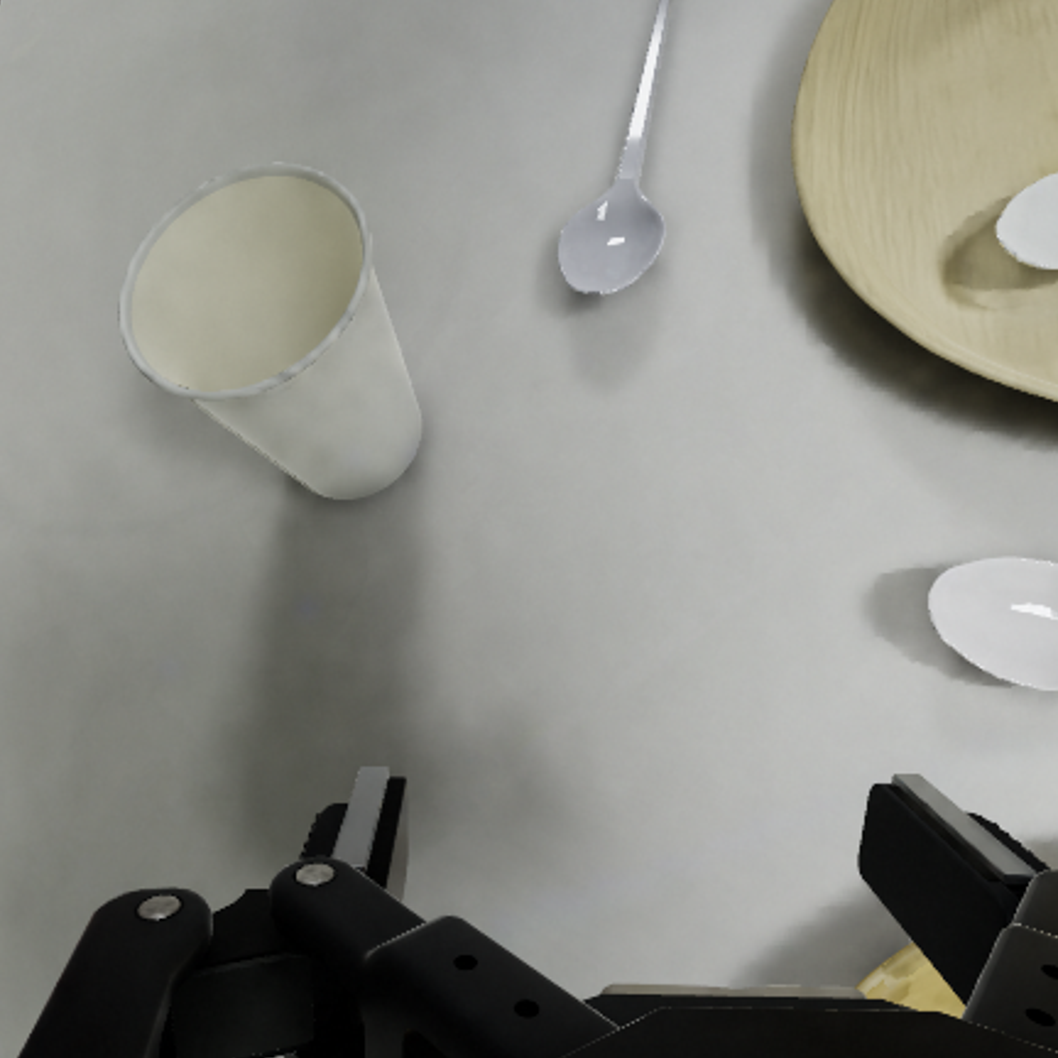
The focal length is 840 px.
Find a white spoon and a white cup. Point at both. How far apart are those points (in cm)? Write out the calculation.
White spoon: pixel (1007, 633), depth ≈ 24.3 cm
White cup: pixel (231, 253), depth ≈ 26.5 cm
Gap in the image plane ≈ 26.2 cm
Depth gap = 26.5 - 24.3 = 2.2 cm
Straight-line distance = √(gap in the image plane² + depth gap²) = √(26.2² + 2.2²) = 26.3 cm
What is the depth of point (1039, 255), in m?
0.26
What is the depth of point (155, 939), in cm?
9.7
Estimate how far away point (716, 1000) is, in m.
0.09
